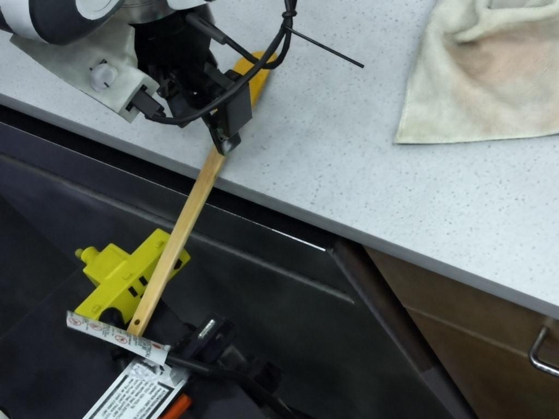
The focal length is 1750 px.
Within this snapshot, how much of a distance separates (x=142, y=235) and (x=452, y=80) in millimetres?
497

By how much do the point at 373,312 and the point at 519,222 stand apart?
26.4 cm

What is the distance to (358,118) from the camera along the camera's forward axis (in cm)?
149.7

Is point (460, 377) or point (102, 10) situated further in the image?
point (460, 377)

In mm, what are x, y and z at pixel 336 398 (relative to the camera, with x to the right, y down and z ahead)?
(67, 223, 2065)

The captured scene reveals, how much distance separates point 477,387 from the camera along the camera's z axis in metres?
1.726

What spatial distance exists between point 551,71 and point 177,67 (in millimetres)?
311

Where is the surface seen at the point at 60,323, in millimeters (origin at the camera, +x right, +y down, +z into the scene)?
(-199, 103, 1590)

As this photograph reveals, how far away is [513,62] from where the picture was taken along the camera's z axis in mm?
1461

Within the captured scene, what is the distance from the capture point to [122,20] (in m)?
1.303

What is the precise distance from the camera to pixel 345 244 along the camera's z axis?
60.45 inches

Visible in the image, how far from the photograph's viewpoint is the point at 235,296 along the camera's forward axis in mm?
1853

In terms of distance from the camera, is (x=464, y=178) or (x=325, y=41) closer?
(x=464, y=178)

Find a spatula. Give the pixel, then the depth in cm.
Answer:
[175, 249], 148.9 cm

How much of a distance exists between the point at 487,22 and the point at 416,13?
0.096 meters

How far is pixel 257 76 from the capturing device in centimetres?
154.9

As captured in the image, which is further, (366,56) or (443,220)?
(366,56)

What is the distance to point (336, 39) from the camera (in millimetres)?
1551
